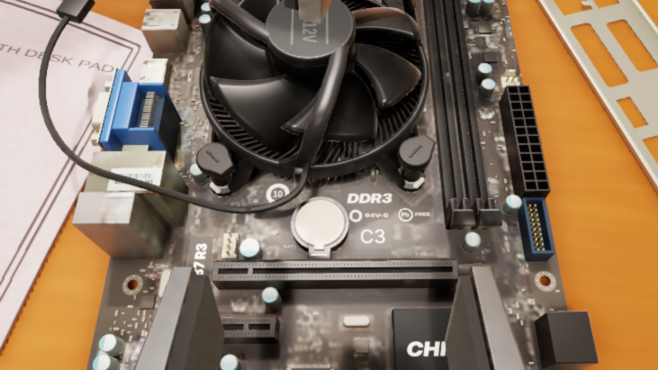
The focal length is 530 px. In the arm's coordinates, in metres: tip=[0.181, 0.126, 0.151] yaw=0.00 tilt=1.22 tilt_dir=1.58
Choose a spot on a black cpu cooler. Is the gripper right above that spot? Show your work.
Black cpu cooler: pixel (249, 76)
Going straight down, the gripper lands at: (340, 364)
Offset right in the picture ≈ -0.034 m
Offset up in the picture ≈ 0.097 m
Picture right, in the arm's axes = (cos(yaw), sin(yaw)) = (cos(0.00), sin(0.00)) = (1.000, 0.000)
Picture up, in the arm's axes = (-sin(yaw), cos(yaw)) = (0.000, 1.000)
Move = offset right · picture right + offset up · picture up = -0.034 · (1.000, 0.000) + 0.097 · (0.000, 1.000) = (-0.034, 0.097) m
New position = tip + move = (0.181, 0.126) + (-0.034, 0.097) = (0.147, 0.223) m
Length of the move = √((-0.034)² + 0.097²) = 0.103 m
Lined up (within 0.02 m)? 0.103 ≥ 0.02, so no
